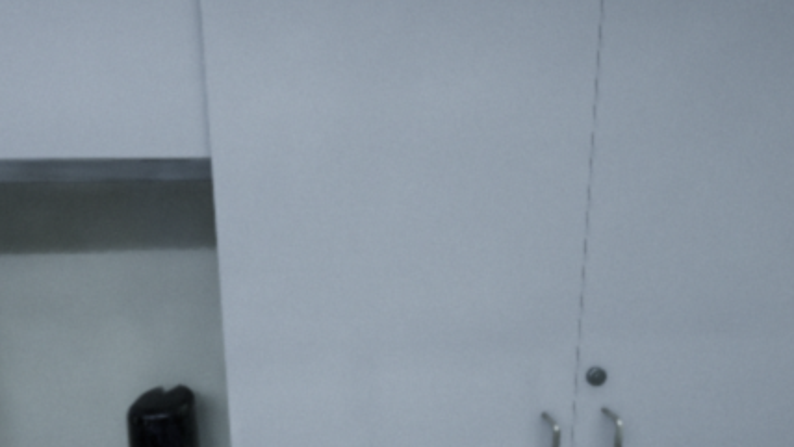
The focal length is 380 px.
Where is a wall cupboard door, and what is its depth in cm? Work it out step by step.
Pixel: (431, 32)
Opposite edges: (217, 233), (585, 233)
Size in the image = 585 - 217 = 368 px
True size: about 41.3 cm
Distance = focal length * true size / size in the image = 380 * 41.3 / 368 = 42.6 cm
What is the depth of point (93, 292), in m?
0.709
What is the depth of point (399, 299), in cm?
42.5
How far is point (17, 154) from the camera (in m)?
0.371
